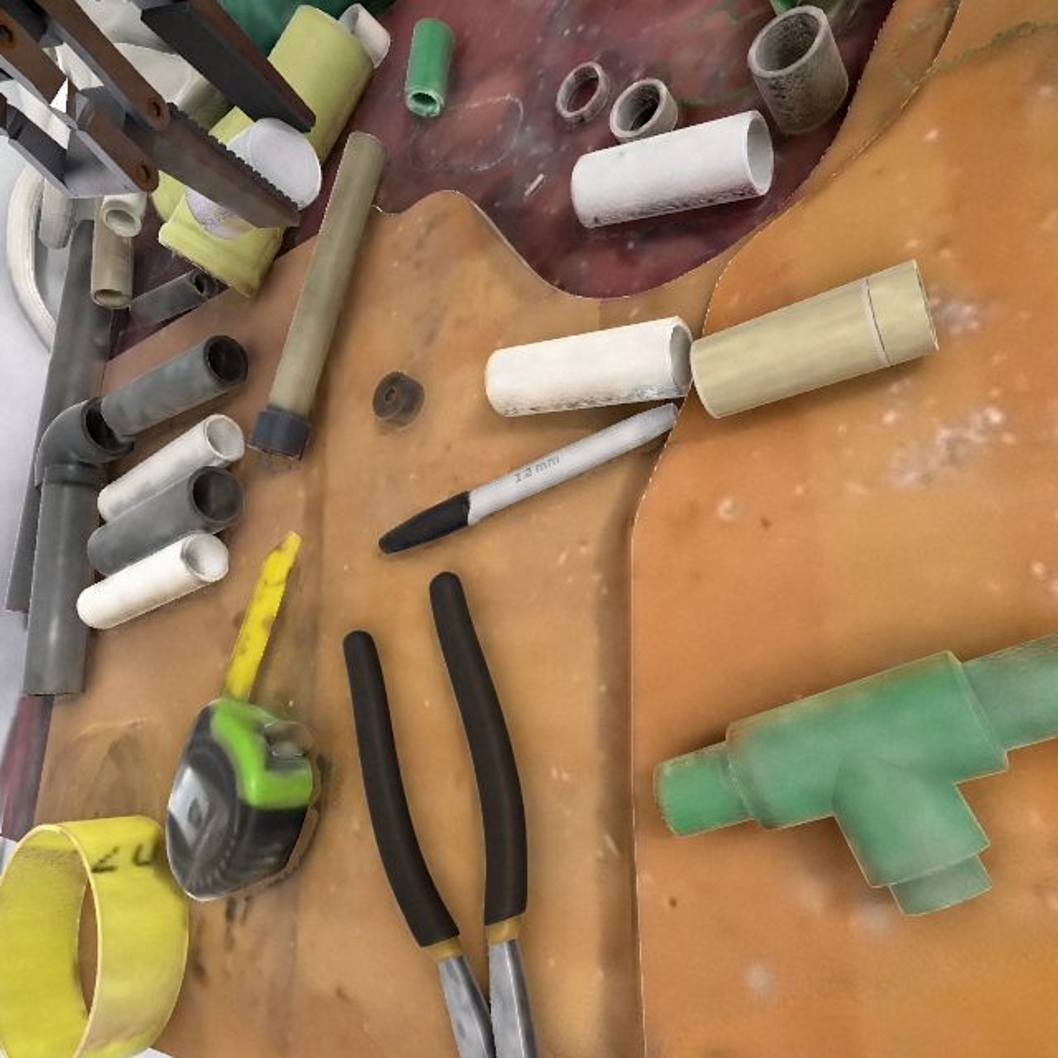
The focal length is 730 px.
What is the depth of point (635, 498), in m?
0.250
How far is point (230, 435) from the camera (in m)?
0.412
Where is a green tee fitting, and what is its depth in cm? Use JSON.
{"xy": [891, 805], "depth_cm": 15.7}
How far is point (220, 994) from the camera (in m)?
0.322
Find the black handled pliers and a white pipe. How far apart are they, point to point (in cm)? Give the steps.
Black handled pliers: pixel (483, 711), depth ~ 25.5 cm
White pipe: pixel (729, 167), depth ~ 24.1 cm
Difference in the image plane ~ 20.1 cm
Depth difference = 25.5 - 24.1 = 1.4 cm
Distance = sqrt(difference in the image plane**2 + depth difference**2) = sqrt(20.1**2 + 1.4**2) = 20.1 cm
